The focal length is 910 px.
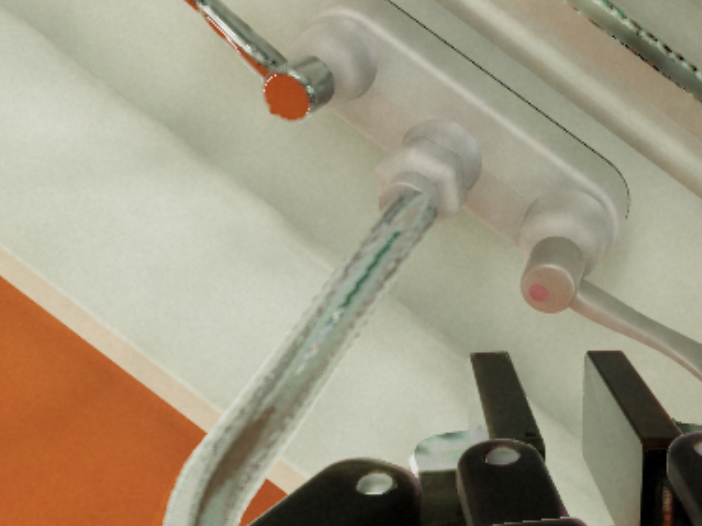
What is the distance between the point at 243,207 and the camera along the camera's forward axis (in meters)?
0.390

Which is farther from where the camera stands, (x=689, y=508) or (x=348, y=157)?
(x=348, y=157)

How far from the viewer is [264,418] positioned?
0.204m

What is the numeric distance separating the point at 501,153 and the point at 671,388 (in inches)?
4.98

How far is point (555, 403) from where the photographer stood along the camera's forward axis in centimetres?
39.3

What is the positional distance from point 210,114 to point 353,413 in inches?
5.52

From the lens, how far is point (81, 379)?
1.036 feet

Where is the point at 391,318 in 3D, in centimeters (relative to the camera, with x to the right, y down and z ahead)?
(1.7, 2.3, 38.9)

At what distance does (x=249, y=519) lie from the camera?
1.024 feet

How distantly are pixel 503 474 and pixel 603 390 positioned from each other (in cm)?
4.2

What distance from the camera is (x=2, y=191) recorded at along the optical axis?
0.334 meters

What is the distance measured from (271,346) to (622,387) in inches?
8.32

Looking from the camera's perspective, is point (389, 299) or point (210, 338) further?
point (389, 299)

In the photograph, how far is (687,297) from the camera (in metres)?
0.343

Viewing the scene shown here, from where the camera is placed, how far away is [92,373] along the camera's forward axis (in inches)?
12.56

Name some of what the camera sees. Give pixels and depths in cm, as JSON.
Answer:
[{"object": "faucet spout", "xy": [204, 513], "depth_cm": 18.2}, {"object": "faucet handle", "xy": [297, 83], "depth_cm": 28.2}]

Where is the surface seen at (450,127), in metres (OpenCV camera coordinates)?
(0.035, -0.048, 0.318)

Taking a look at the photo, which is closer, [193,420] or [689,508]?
[689,508]
